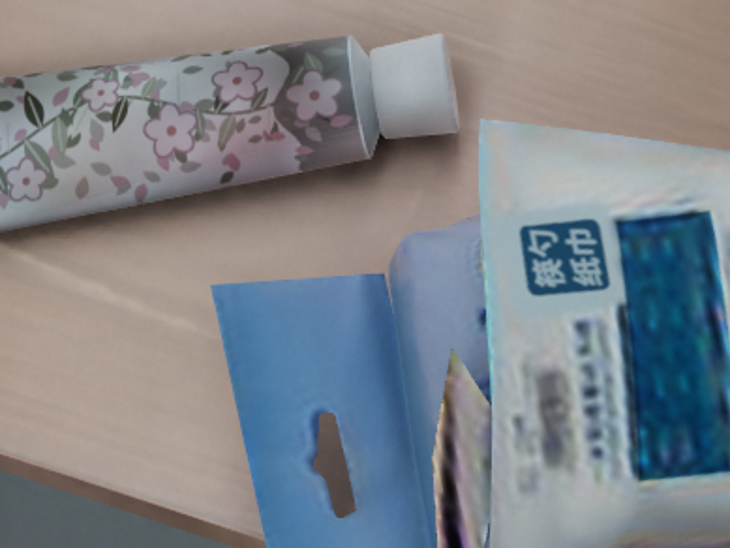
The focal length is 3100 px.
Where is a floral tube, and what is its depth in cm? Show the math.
Position in the image: (156, 111)
Opposite edges: (170, 56), (192, 193)
Apparent size = sqrt((192 - 170)**2 + (193 - 56)**2) = 139 px
Actual size ~ 3.9 cm
Depth = focal length * actual size / apparent size = 3100 * 3.9 / 139 = 87.0 cm
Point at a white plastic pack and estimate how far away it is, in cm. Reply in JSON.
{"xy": [672, 425], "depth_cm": 72.8}
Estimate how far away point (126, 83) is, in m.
0.863
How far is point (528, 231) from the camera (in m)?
0.739
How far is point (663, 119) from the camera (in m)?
0.885
